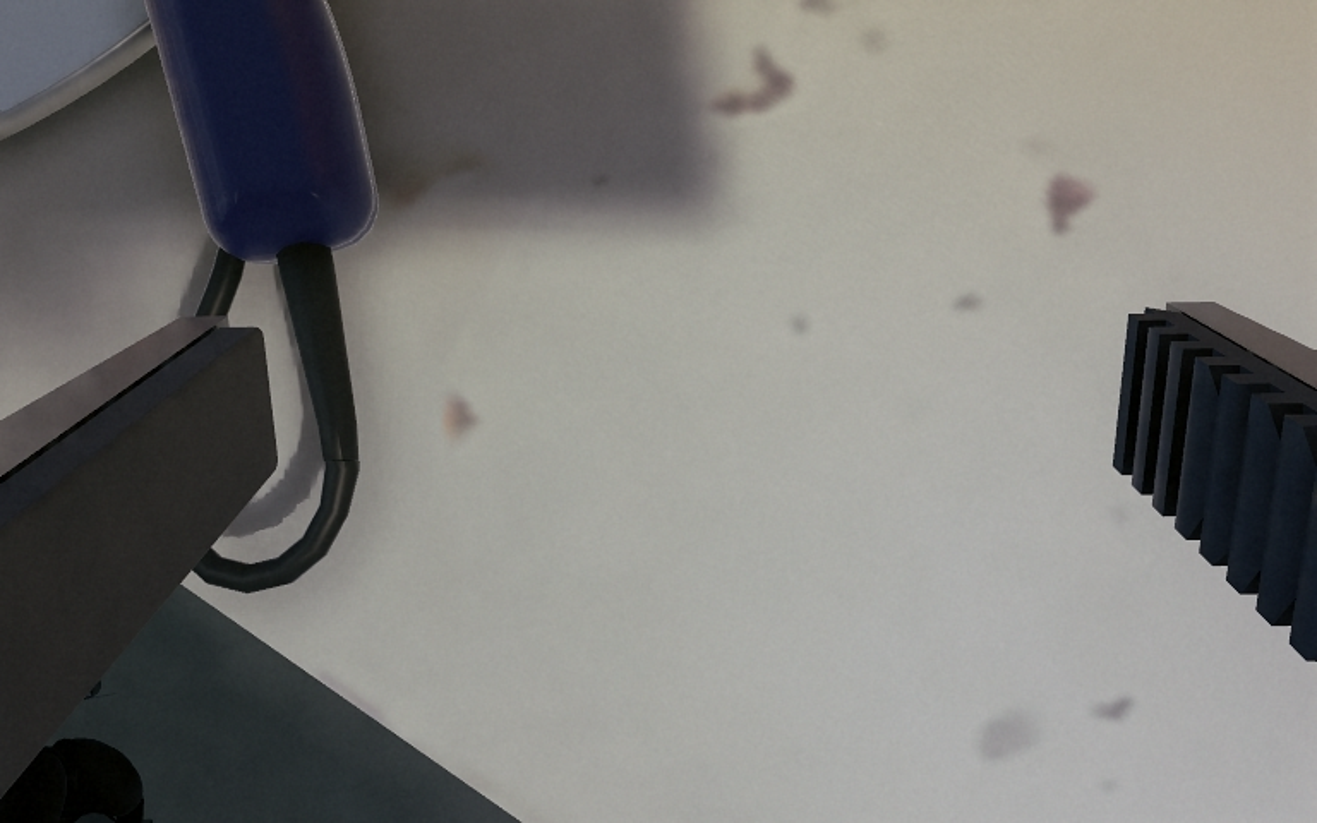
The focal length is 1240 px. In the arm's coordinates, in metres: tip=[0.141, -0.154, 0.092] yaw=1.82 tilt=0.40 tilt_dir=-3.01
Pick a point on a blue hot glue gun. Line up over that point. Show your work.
Blue hot glue gun: at (276, 107)
Spot straight below the gripper: (649, 452)
Error right in the image ~ -0.051 m
Error up in the image ~ 0.046 m
Image right, in the arm's axes = (cos(yaw), sin(yaw)) = (cos(1.82), sin(1.82)) = (-0.247, 0.969)
Image up, in the arm's axes = (-sin(yaw), cos(yaw)) = (-0.969, -0.247)
Move = error right * image right + error up * image up = -0.051 * (-0.247, 0.969) + 0.046 * (-0.969, -0.247) = (-0.032, -0.061) m
Target = tip + move = (0.141, -0.154) + (-0.032, -0.061) = (0.109, -0.215) m
Distance to move = sqrt((-0.032)**2 + (-0.061)**2) = 0.069 m
Already lined up (within 0.02 m)? 0.069 >= 0.02, so no
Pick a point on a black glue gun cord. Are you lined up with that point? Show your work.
Black glue gun cord: at (338, 436)
Spot straight below the gripper: (649, 452)
Error right in the image ~ -0.044 m
Error up in the image ~ 0.002 m
Image right, in the arm's axes = (cos(yaw), sin(yaw)) = (cos(1.82), sin(1.82)) = (-0.247, 0.969)
Image up, in the arm's axes = (-sin(yaw), cos(yaw)) = (-0.969, -0.247)
Move = error right * image right + error up * image up = -0.044 * (-0.247, 0.969) + 0.002 * (-0.969, -0.247) = (0.009, -0.043) m
Target = tip + move = (0.141, -0.154) + (0.009, -0.043) = (0.150, -0.197) m
Distance to move = sqrt(0.009**2 + (-0.043)**2) = 0.044 m
Lined up (within 0.02 m)? 0.044 >= 0.02, so no
